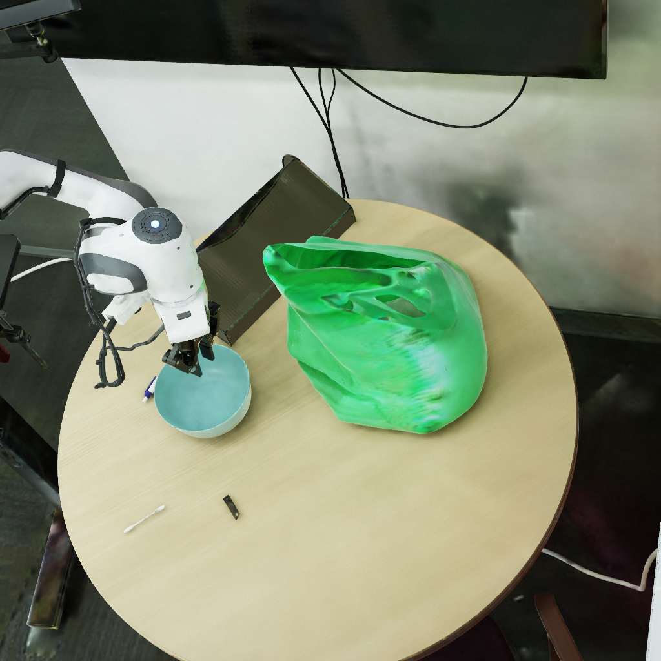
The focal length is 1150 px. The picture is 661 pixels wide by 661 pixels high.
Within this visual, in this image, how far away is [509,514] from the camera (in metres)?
1.813

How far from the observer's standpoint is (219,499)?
75.78 inches

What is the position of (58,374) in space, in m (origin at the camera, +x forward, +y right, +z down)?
(3.015, -0.716, 0.116)

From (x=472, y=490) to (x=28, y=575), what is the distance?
4.425 ft

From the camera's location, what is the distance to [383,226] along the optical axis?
213.8 centimetres

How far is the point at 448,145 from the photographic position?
2.269 m

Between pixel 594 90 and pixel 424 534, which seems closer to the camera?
pixel 424 534

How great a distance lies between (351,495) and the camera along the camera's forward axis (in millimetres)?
1882

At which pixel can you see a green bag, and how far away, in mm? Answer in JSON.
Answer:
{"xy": [398, 306], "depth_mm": 1887}

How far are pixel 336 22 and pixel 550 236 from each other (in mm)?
795

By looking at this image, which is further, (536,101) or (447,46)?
(536,101)

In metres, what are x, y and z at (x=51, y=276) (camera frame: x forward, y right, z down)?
(3.183, -0.776, -0.150)

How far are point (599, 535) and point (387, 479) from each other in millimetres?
834

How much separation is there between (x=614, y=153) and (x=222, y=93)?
77.8 cm

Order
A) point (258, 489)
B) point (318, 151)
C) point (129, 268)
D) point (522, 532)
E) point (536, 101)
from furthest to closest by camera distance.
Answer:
point (318, 151) → point (536, 101) → point (258, 489) → point (522, 532) → point (129, 268)

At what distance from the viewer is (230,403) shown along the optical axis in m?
2.010

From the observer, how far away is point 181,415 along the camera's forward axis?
6.597ft

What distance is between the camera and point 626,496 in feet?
8.377
